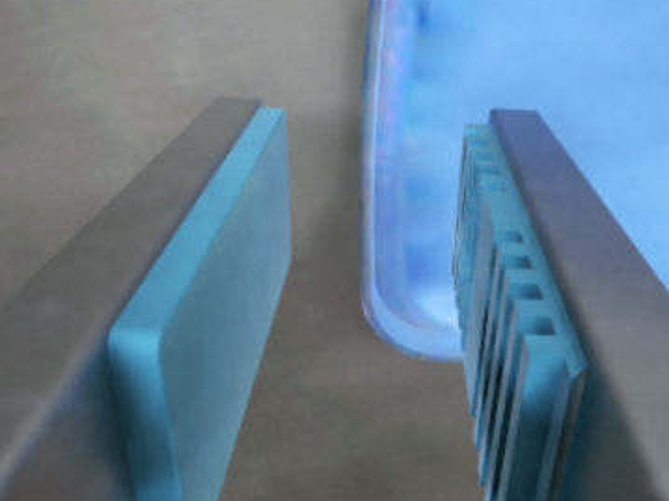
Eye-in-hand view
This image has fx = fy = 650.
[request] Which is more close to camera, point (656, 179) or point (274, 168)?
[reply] point (274, 168)
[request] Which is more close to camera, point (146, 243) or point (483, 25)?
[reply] point (146, 243)
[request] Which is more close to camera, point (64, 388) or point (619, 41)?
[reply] point (64, 388)
